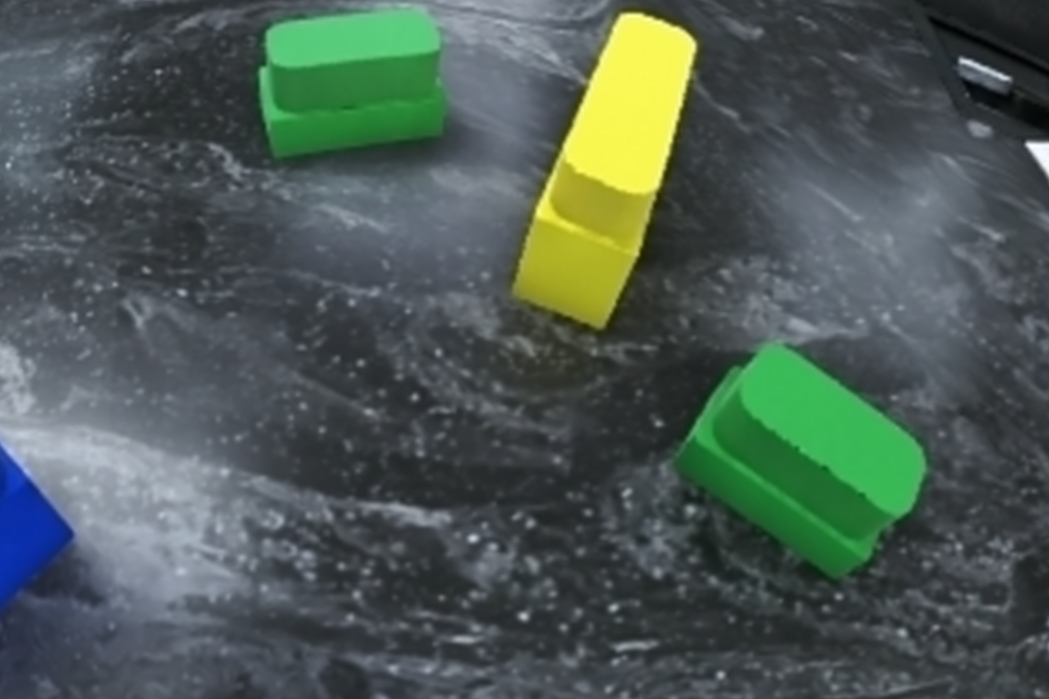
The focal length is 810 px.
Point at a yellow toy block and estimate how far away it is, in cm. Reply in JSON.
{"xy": [574, 244], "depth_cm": 22.6}
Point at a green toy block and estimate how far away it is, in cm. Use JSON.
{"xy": [794, 474], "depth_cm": 20.0}
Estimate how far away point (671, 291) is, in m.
0.263
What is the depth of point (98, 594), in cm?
19.7
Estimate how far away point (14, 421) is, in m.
0.219
